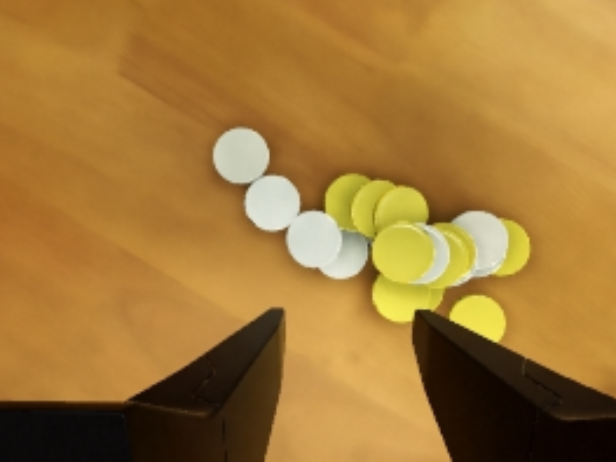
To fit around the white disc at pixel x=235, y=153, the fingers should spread 2.8 cm.
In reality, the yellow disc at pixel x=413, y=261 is 2.8 cm wide.
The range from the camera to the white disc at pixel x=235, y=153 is 19.0 cm.
